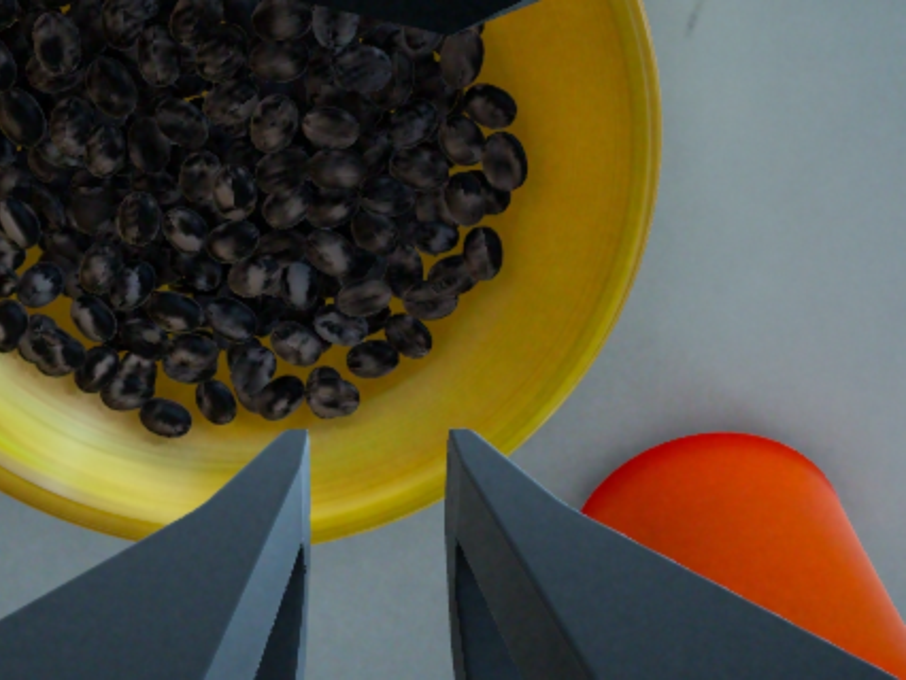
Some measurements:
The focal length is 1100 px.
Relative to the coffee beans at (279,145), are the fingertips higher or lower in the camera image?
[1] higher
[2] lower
2
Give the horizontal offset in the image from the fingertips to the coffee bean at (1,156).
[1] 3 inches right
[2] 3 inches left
2
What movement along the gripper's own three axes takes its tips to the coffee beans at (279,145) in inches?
1 inch left, 1 inch up and 3 inches forward
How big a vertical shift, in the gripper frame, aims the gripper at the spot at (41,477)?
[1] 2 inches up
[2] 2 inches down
2
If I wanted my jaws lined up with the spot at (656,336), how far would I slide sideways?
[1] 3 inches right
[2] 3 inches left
1
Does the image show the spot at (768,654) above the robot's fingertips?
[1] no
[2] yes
1
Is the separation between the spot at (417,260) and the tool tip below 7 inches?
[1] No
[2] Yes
2
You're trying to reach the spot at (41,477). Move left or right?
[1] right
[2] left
2
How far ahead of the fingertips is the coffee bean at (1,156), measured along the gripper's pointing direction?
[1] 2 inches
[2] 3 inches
2
